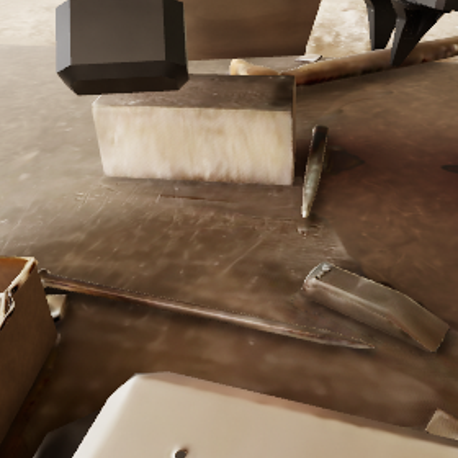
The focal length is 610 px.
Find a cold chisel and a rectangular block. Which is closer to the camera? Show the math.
Cold chisel: at (370, 311), depth ≈ 34.1 cm
Rectangular block: at (198, 126), depth ≈ 46.4 cm
Depths: 34.1 < 46.4
Closer: cold chisel
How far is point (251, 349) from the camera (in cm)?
33.9
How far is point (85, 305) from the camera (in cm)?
37.3
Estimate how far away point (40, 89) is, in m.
0.66
